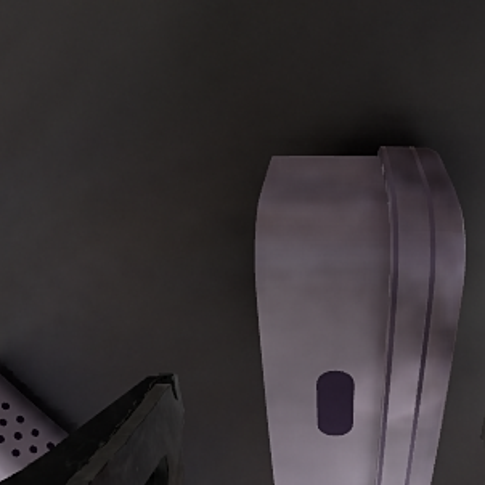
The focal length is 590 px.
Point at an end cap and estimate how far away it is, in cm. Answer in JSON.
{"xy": [360, 317], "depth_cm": 9.2}
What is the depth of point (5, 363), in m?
0.228
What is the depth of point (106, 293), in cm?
17.8
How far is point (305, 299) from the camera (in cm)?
9.1
